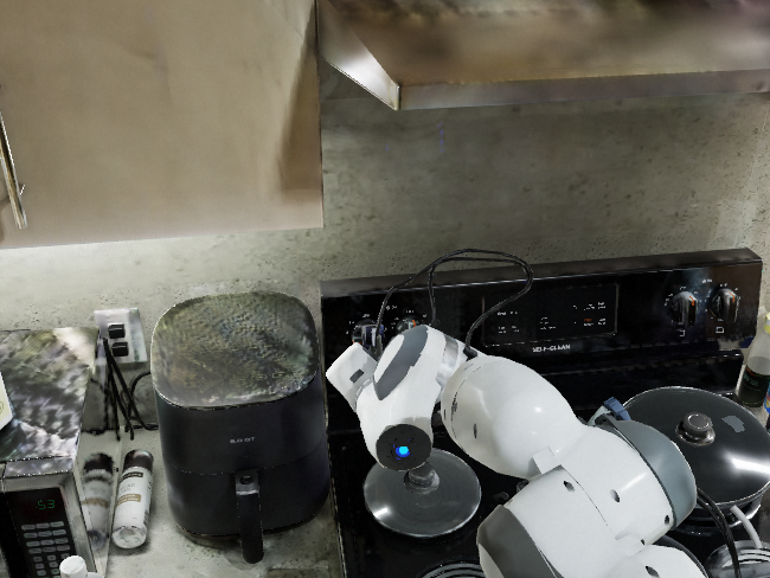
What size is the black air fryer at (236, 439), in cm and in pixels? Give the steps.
True size ~ 42.5 cm
Edges: (224, 292), (247, 562)
Size in pixels = sqrt((247 - 224)**2 + (562 - 292)**2) = 271 px
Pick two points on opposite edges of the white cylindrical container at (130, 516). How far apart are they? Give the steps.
True size ~ 13.5 cm
Edges: (127, 548), (137, 466)
Size in pixels = sqrt((137 - 127)**2 + (548 - 466)**2) = 83 px
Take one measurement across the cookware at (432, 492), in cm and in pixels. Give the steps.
True size ~ 19.0 cm
Edges: (366, 508), (479, 482)
Size in pixels = sqrt((479 - 366)**2 + (508 - 482)**2) = 116 px
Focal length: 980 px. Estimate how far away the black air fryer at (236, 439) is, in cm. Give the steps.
Distance from the camera = focal length * true size / size in pixels = 980 * 42.5 / 271 = 153.7 cm
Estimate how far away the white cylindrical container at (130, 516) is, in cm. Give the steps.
Distance from the camera = focal length * true size / size in pixels = 980 * 13.5 / 83 = 159.4 cm
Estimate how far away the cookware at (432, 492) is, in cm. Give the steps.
Distance from the camera = focal length * true size / size in pixels = 980 * 19.0 / 116 = 160.5 cm
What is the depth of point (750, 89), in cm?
109.5
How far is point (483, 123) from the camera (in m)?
1.565
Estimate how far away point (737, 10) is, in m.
1.133
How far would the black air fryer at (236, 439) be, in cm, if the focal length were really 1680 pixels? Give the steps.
Distance from the camera = focal length * true size / size in pixels = 1680 * 42.5 / 271 = 263.5 cm
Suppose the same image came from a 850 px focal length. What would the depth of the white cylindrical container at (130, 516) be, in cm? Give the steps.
Distance from the camera = focal length * true size / size in pixels = 850 * 13.5 / 83 = 138.3 cm
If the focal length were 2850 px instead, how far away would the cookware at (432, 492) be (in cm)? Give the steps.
Distance from the camera = focal length * true size / size in pixels = 2850 * 19.0 / 116 = 466.8 cm
